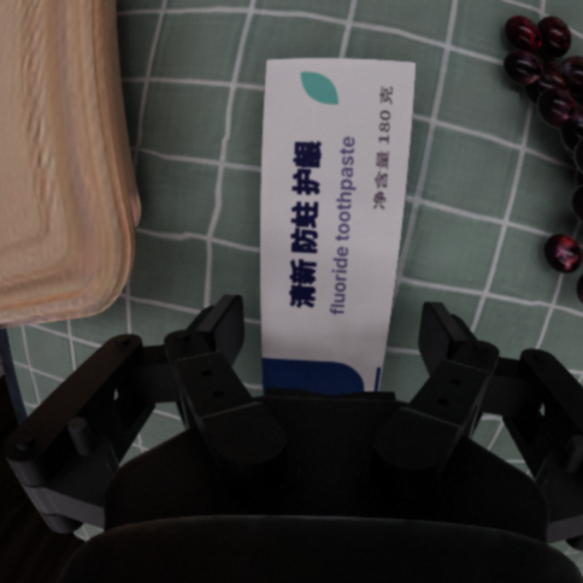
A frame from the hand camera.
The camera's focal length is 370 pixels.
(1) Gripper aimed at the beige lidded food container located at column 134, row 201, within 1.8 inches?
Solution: No
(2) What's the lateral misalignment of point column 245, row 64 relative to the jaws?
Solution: 1.6 inches to the left
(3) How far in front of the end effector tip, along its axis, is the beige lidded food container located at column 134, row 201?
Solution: Roughly 0.8 inches
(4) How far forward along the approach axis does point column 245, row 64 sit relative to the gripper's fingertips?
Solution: Roughly 1.3 inches
